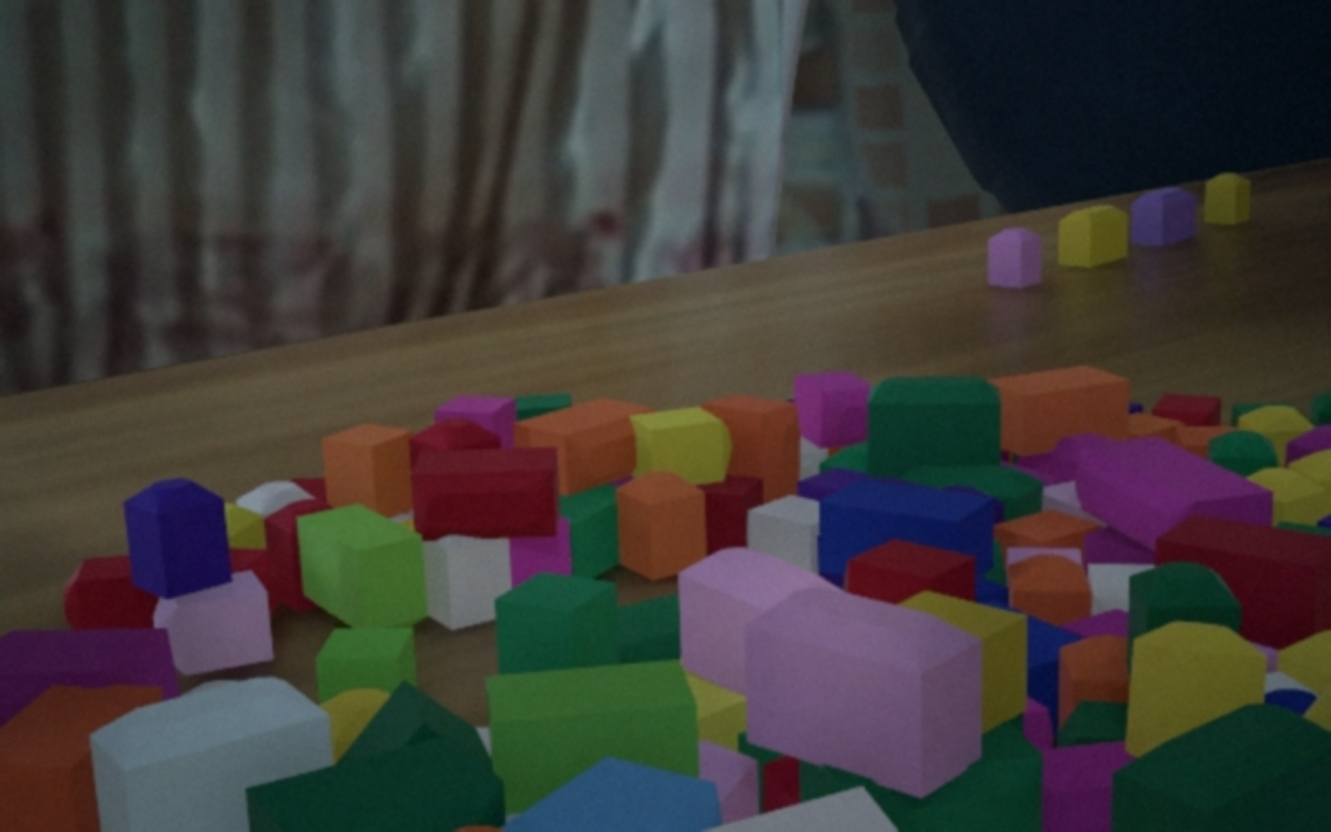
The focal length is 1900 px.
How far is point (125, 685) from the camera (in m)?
0.162
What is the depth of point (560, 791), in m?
0.139
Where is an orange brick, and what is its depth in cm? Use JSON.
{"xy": [606, 442], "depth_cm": 23.9}
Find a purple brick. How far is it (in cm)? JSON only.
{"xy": [1149, 219], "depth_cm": 44.2}
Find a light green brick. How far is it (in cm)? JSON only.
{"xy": [389, 570], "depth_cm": 21.2}
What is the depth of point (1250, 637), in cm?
18.6
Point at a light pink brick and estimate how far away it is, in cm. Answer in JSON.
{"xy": [876, 704], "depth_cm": 13.8}
